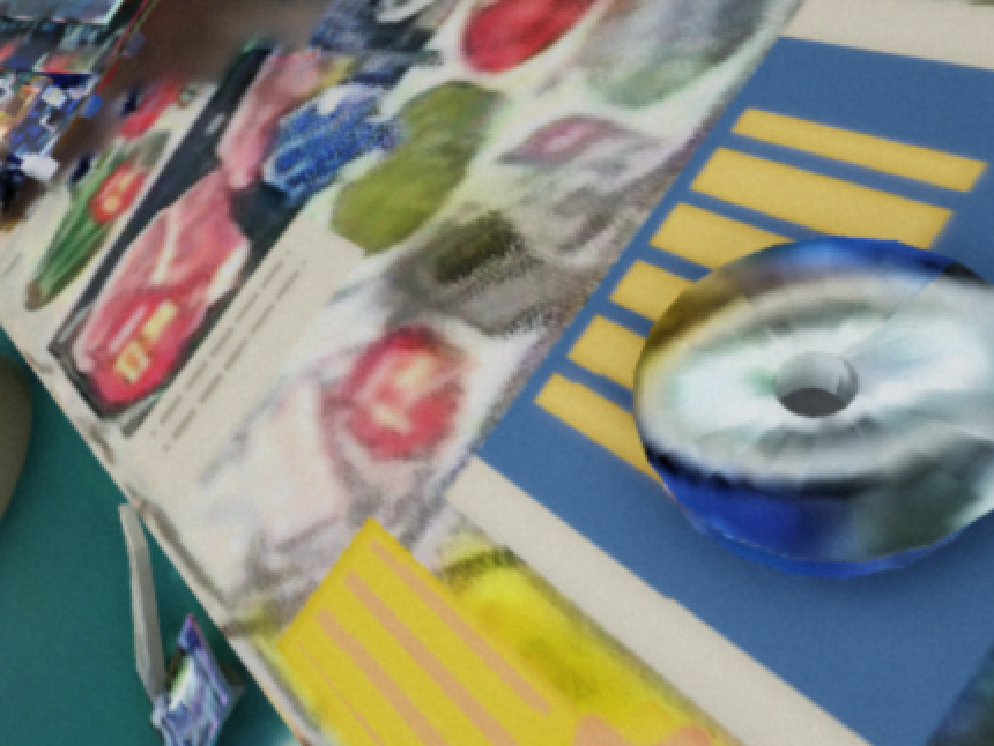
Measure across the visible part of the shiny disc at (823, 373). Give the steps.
Real size ≈ 3.7 cm
Edge pixels: (739, 256), (945, 544)
Apparent size = √((945 − 739)² + (544 − 256)²) = 354 px
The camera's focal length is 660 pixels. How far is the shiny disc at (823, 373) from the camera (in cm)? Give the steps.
Distance from the camera = focal length × real size ÷ apparent size = 660 × 3.7 ÷ 354 = 6.9 cm
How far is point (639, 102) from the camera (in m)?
0.115
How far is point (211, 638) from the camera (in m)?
0.145
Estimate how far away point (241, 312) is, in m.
0.142
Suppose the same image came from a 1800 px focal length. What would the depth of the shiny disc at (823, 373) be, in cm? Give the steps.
Distance from the camera = focal length × real size ÷ apparent size = 1800 × 3.7 ÷ 354 = 18.8 cm
